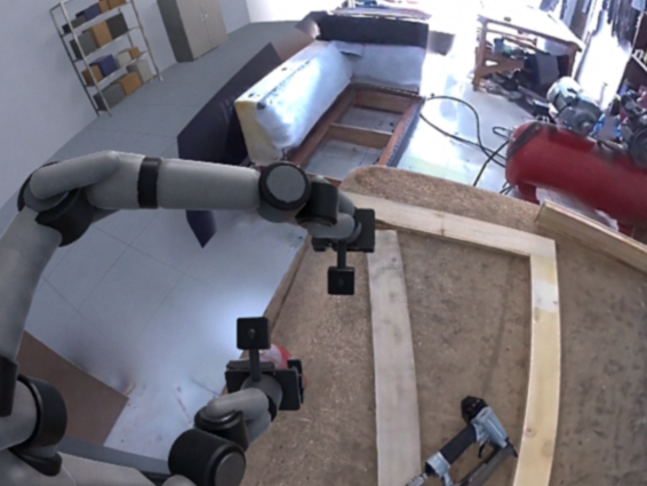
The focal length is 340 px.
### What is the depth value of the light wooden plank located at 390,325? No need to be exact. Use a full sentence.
The light wooden plank located at 390,325 sits 68 centimeters from the camera.

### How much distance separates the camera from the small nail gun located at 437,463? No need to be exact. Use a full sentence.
The small nail gun located at 437,463 lies at roughly 46 centimeters from the camera.

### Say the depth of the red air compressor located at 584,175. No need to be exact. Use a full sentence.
Looking through the camera, the red air compressor located at 584,175 is about 130 centimeters away.

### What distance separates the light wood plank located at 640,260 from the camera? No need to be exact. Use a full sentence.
The estimated depth of the light wood plank located at 640,260 from the camera is 69 centimeters.

